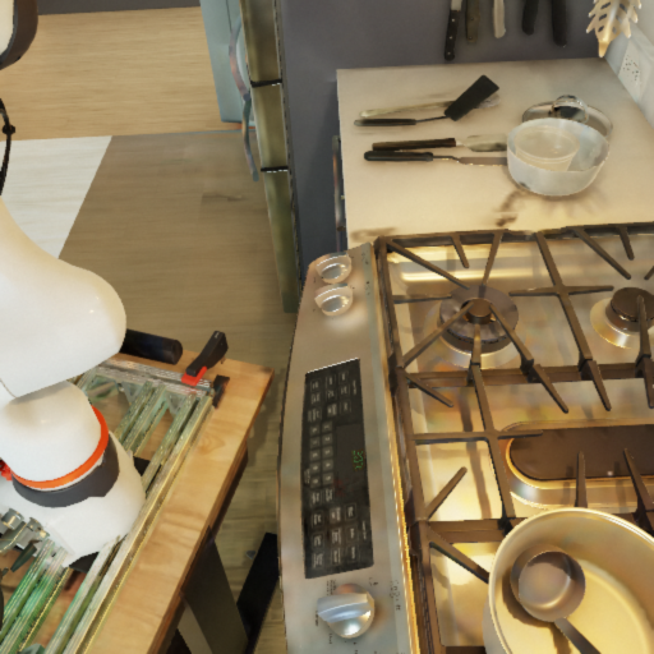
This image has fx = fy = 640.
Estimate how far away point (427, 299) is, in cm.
92.5
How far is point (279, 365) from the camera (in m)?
2.074
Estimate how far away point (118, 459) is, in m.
0.823
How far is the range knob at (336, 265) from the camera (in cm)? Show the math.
Real span: about 5.5 cm
Edges: (319, 274), (350, 259)
Span in pixels = sqrt((350 - 319)^2 + (274 - 259)^2) = 34 px
Depth = focal length * real span / span in pixels = 640 * 5.5 / 34 = 103.5 cm
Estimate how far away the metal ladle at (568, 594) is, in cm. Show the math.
Real span: about 5.4 cm
Edges: (544, 620), (584, 579)
Span in pixels = sqrt((584 - 544)^2 + (620 - 579)^2) = 57 px
Depth = focal length * real span / span in pixels = 640 * 5.4 / 57 = 60.6 cm
